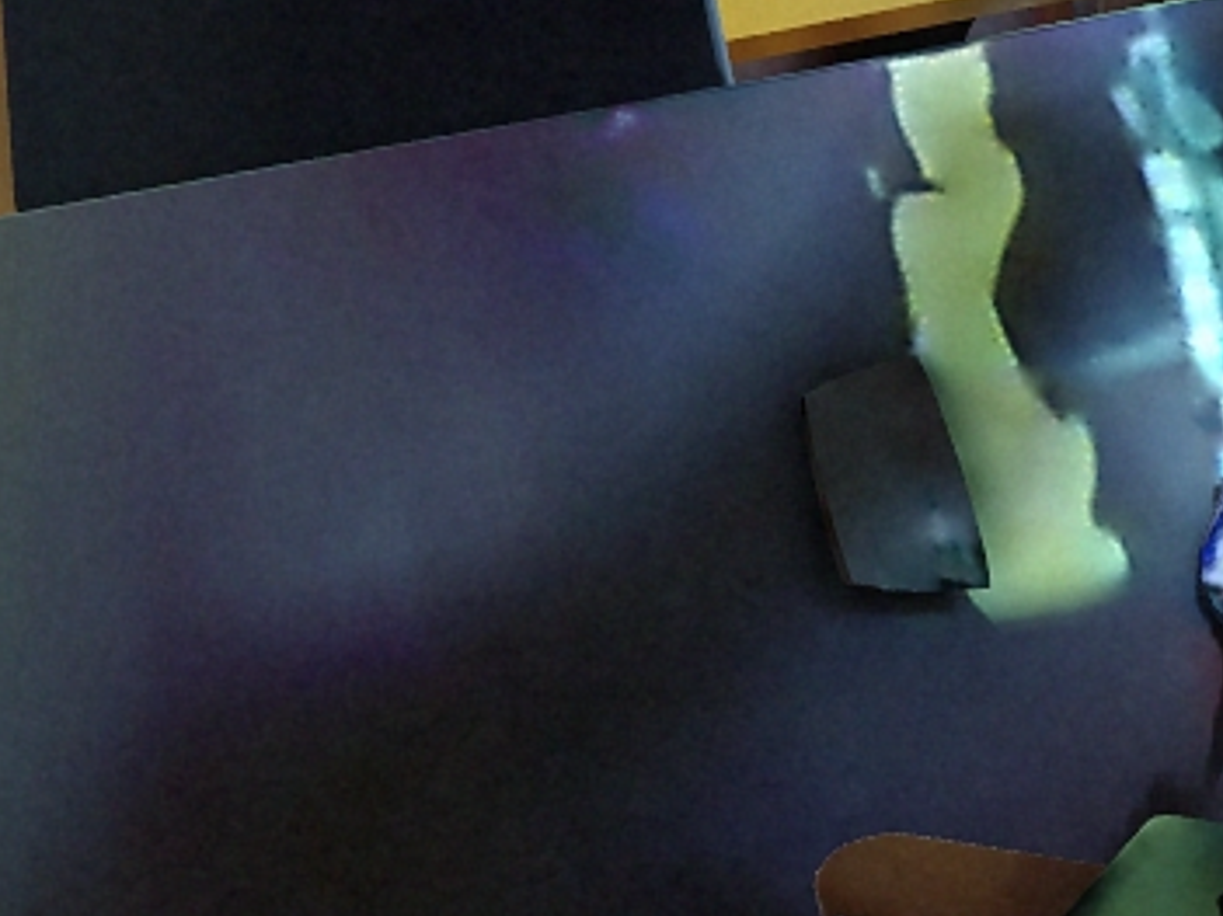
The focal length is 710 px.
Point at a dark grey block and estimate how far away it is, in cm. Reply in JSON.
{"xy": [897, 485], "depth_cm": 13.7}
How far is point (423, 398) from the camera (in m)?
0.155
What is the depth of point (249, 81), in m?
0.262
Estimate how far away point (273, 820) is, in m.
0.147
